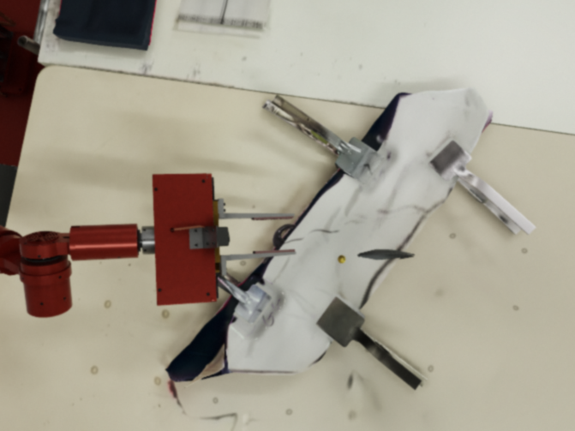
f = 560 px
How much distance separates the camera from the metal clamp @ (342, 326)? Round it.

32 in

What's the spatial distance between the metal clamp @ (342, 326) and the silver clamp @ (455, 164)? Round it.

11 in

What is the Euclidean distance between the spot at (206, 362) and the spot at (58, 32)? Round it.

24 in

